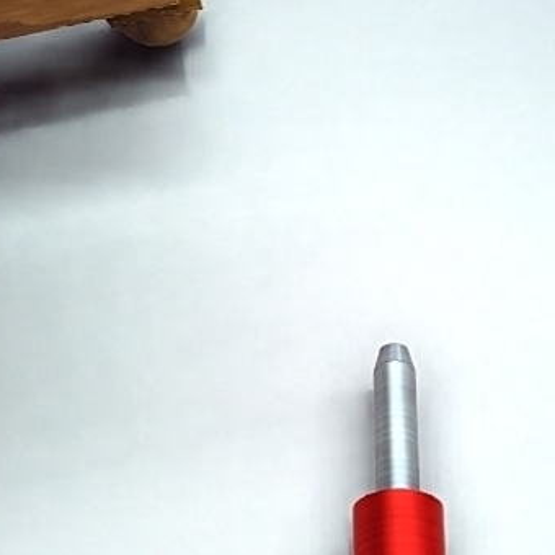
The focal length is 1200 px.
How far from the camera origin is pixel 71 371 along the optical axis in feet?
0.593

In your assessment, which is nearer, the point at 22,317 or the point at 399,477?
the point at 399,477

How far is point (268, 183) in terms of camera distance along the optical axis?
0.198 m

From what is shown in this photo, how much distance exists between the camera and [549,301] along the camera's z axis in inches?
7.05

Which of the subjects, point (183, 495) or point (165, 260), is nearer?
point (183, 495)

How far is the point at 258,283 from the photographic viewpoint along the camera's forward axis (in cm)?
18.7

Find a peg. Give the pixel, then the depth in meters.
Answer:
(386,519), 0.148 meters

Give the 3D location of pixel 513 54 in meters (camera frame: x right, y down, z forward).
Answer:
(0.041, -0.039, 0.210)

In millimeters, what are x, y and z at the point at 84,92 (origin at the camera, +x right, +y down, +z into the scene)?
(-34, -32, 215)

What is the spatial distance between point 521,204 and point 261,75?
53 mm

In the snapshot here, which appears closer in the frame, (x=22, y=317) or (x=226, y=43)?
(x=22, y=317)

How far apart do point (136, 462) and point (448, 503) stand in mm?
44

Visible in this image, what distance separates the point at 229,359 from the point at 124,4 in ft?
0.185

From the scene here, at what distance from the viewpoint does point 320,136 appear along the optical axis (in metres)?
0.203

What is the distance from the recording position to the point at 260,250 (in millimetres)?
190

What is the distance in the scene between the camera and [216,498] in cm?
16.6

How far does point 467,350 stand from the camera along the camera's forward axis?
17.6 cm
